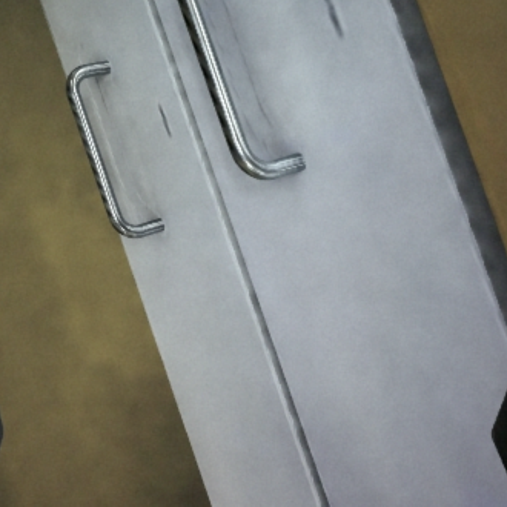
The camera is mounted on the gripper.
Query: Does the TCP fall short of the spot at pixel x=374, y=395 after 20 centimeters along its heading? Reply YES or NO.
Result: NO.
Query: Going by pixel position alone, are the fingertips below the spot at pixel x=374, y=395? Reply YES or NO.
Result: NO.
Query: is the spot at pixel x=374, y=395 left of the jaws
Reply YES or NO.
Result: NO.
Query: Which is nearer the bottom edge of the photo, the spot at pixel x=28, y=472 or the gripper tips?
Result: The spot at pixel x=28, y=472.
